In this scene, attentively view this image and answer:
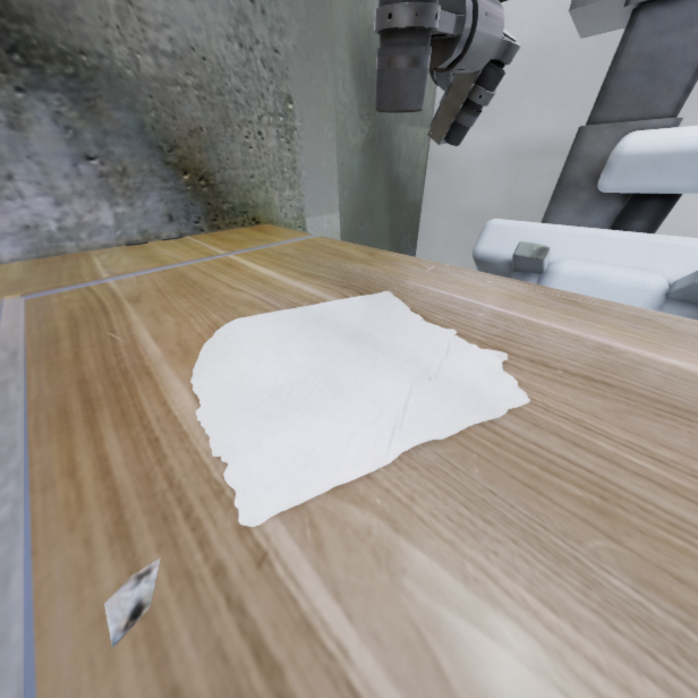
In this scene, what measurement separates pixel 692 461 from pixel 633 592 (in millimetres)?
90

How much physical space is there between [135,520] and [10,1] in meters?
0.71

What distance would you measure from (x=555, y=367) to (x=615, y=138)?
643 millimetres

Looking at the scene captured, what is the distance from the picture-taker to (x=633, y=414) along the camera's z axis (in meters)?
0.15

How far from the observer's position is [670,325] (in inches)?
9.08

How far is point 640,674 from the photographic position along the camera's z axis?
0.236ft

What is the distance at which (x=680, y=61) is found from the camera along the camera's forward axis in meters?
0.41

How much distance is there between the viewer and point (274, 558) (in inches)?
3.85

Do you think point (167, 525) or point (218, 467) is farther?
point (218, 467)

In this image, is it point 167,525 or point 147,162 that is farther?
point 147,162

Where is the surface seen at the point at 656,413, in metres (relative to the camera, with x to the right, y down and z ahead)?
(0.194, 0.040, 0.149)

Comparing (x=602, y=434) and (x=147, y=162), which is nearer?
(x=602, y=434)

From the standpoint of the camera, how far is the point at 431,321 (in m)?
0.25

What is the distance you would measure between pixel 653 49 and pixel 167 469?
90.4 cm

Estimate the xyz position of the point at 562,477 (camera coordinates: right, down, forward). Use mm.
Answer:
(107, 64, 119)

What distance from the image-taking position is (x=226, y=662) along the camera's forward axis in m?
0.08

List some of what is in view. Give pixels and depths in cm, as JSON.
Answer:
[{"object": "white paper", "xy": [306, 432], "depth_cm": 14.2}]

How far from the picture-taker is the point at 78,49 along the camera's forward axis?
0.40 meters
